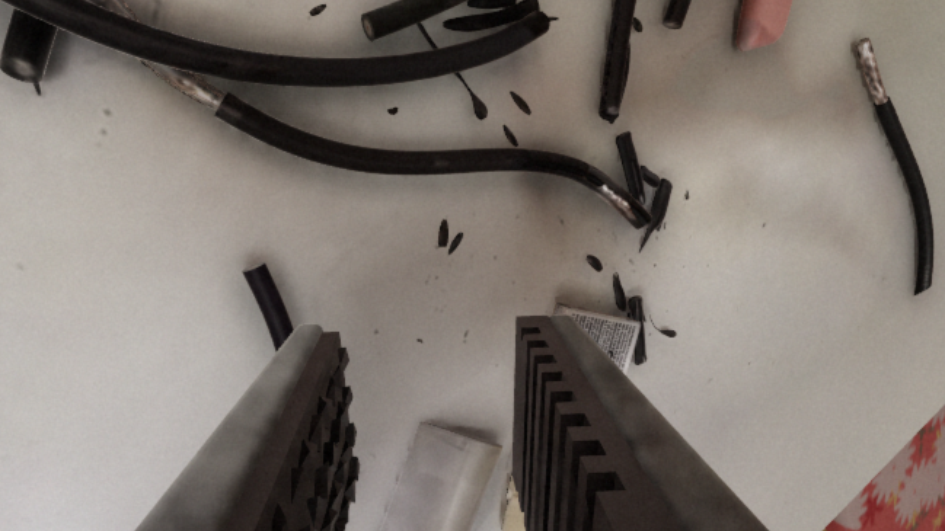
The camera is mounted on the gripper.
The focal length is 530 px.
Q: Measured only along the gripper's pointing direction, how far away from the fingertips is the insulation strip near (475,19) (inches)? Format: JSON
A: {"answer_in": 2.8}
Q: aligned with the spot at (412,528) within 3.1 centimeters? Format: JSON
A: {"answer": false}
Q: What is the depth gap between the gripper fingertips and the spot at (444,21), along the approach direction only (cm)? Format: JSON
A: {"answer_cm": 6.8}
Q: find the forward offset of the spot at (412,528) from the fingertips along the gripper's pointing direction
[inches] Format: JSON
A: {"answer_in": 1.8}
